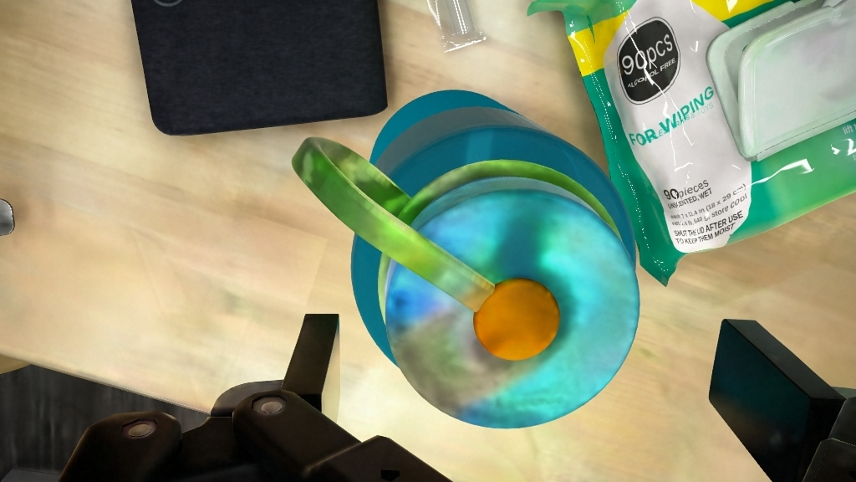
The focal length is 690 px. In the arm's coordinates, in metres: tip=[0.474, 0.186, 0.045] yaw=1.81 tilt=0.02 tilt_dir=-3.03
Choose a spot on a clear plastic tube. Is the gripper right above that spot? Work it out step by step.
Clear plastic tube: pixel (461, 18)
Spot straight below the gripper: (514, 323)
Offset right in the image ≈ 0.000 m
Offset up in the image ≈ 0.081 m
Image right, in the arm's axes = (cos(yaw), sin(yaw)) = (cos(1.81), sin(1.81)) = (-0.237, 0.972)
Image up, in the arm's axes = (-sin(yaw), cos(yaw)) = (-0.972, -0.237)
Move = offset right × image right + offset up × image up = 0.000 × (-0.237, 0.972) + 0.081 × (-0.972, -0.237) = (-0.079, -0.019) m
Goal = tip + move = (0.474, 0.186) + (-0.079, -0.019) = (0.395, 0.167) m
Length of the move = √((-0.079)² + (-0.019)²) = 0.081 m
Lined up (within 0.02 m)? 0.081 ≥ 0.02, so no
